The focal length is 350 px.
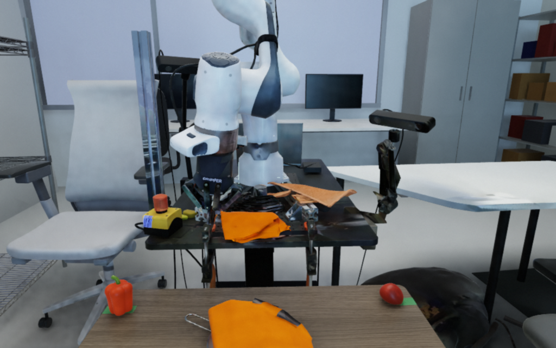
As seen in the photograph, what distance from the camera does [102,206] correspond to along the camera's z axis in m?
1.855

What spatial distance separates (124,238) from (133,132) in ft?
1.930

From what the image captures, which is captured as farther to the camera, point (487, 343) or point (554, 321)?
point (487, 343)

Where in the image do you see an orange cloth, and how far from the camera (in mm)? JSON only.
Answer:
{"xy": [233, 230], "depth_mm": 900}

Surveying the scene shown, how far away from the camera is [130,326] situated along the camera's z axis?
25.42 inches

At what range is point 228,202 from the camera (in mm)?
745

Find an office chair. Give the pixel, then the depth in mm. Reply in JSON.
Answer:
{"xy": [94, 192], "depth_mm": 1767}

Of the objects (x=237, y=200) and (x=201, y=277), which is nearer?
(x=237, y=200)

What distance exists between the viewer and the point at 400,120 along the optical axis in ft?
2.980

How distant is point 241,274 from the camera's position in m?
2.112

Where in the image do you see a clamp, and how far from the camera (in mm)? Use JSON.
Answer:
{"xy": [209, 267], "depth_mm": 870}

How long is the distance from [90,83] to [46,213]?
67.1 cm

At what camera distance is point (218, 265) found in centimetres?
223.4

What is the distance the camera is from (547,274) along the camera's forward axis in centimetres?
70.4

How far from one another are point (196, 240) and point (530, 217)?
1.893 meters

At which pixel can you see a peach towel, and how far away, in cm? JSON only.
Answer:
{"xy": [311, 194], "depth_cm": 102.8}

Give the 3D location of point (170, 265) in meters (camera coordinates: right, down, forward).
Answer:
(-0.688, 0.587, 2.233)

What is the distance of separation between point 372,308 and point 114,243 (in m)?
1.056

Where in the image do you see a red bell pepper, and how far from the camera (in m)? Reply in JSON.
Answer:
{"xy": [124, 295], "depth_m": 0.668}

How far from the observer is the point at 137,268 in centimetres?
219.4

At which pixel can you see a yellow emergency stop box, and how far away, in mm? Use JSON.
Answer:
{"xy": [170, 219], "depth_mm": 911}

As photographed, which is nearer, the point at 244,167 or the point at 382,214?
the point at 382,214

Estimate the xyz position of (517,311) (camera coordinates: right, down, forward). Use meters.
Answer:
(1.204, 0.691, 1.747)
